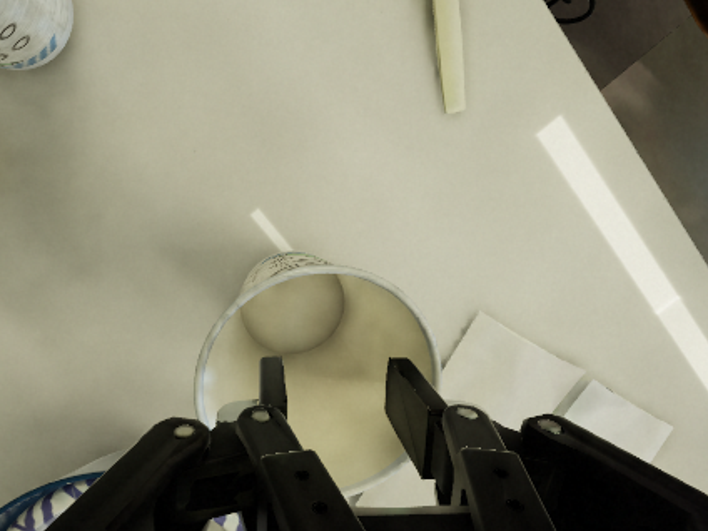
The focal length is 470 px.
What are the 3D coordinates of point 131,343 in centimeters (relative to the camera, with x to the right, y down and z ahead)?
(-13.0, 4.5, 25.9)

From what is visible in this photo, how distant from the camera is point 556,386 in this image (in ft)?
1.049

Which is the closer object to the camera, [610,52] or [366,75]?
[366,75]

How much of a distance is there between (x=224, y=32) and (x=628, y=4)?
1282 mm

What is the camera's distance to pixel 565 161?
0.295 metres

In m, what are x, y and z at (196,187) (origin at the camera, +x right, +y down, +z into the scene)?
(-0.088, -0.043, 0.250)

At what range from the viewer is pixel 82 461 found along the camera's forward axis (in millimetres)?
267

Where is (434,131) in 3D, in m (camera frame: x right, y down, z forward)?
(0.043, -0.076, 0.274)

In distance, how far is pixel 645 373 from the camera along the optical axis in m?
0.340

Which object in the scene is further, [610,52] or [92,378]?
[610,52]

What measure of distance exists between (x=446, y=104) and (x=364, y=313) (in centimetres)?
12.5

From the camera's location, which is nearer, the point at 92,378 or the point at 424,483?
the point at 92,378

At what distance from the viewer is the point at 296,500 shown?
0.082 m

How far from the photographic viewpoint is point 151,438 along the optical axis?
10.1 centimetres

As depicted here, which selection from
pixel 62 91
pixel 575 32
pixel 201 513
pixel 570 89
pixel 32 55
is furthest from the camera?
pixel 575 32

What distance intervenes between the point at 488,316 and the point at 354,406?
120 millimetres

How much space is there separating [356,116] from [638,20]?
1.255 m

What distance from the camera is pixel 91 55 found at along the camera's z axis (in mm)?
224

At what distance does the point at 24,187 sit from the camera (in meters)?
0.229

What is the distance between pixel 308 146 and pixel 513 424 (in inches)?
8.62

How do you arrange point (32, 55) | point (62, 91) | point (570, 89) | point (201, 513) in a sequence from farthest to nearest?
point (570, 89) → point (62, 91) → point (32, 55) → point (201, 513)

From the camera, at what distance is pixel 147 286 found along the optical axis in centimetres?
25.5

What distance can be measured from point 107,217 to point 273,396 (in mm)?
170
